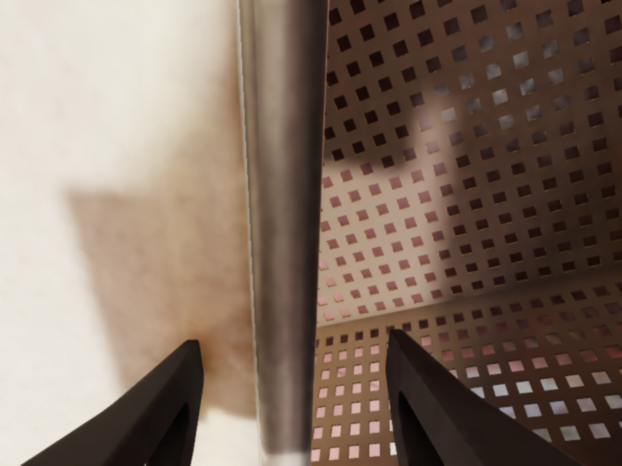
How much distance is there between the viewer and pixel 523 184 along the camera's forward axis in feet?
0.77

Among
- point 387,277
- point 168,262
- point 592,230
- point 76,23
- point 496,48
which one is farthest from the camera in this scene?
point 387,277

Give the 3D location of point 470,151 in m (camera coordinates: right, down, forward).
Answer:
(0.085, -0.044, 0.233)

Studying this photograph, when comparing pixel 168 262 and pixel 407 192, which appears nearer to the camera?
pixel 168 262

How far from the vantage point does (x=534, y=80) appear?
0.21 meters

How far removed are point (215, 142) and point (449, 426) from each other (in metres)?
0.07

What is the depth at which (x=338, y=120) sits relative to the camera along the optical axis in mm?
242

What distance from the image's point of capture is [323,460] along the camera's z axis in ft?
0.79

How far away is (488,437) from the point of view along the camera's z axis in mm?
63

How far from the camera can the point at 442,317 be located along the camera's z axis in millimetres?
289

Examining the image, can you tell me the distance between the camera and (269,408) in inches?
4.18

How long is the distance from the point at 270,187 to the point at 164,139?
0.081ft

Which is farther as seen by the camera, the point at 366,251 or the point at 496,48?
the point at 366,251

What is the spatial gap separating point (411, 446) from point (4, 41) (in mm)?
112

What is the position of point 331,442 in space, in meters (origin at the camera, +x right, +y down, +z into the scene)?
(0.012, 0.119, 0.247)

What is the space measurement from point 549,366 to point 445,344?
56mm

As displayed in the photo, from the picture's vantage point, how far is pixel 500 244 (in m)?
0.25

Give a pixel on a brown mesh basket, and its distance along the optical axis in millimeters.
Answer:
[584, 281], 247 millimeters
